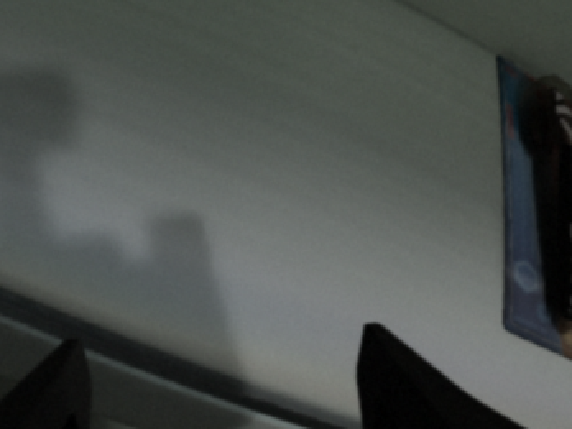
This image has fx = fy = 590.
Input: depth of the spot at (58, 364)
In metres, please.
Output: 0.093 metres
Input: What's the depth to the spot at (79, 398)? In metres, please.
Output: 0.102 metres
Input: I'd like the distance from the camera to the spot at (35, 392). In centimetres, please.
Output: 8.2 centimetres
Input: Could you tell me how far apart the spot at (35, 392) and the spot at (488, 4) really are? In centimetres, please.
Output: 38.3 centimetres
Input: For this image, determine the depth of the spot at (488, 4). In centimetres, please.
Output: 37.5 centimetres
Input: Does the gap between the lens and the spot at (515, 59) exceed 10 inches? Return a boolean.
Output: True
